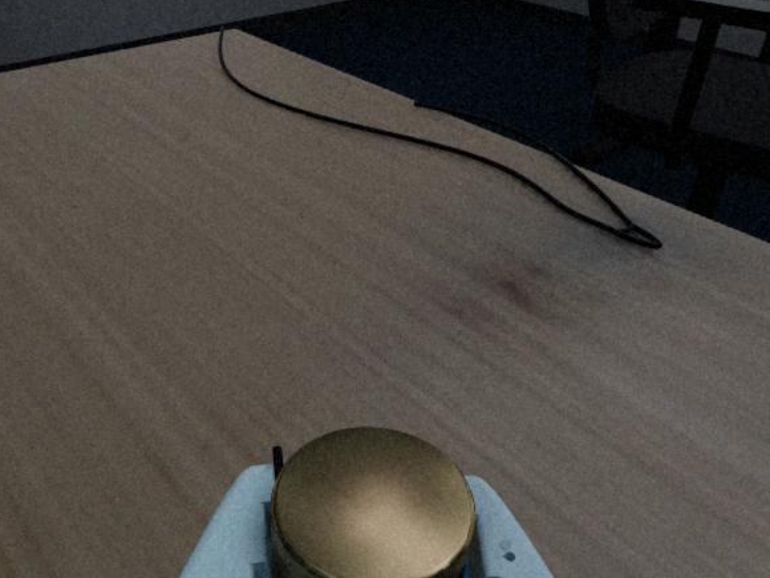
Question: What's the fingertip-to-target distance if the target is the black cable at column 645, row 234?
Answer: 39.5 centimeters away.

